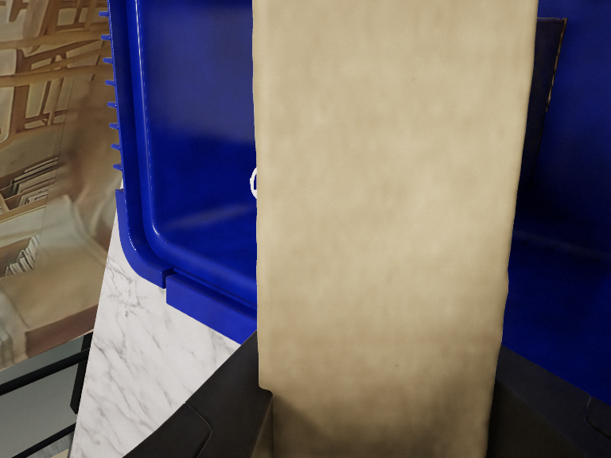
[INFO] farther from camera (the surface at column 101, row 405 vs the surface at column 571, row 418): surface at column 101, row 405
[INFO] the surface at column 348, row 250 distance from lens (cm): 7.3
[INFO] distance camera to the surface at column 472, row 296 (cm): 7.6
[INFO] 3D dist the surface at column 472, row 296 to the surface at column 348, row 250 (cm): 1.7
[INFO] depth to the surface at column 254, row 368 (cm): 8.5
